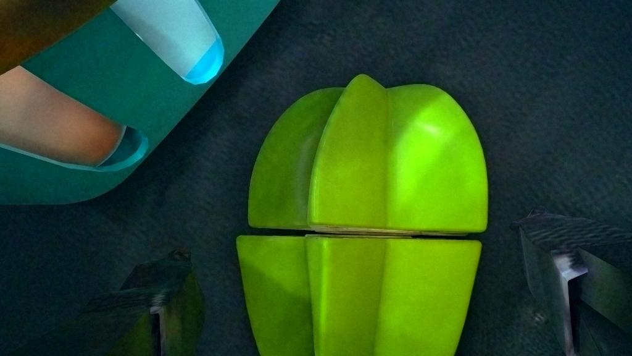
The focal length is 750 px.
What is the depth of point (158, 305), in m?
0.126
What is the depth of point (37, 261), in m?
0.196
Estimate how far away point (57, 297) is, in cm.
19.2
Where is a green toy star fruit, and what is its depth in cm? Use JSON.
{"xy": [427, 142], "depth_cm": 14.5}
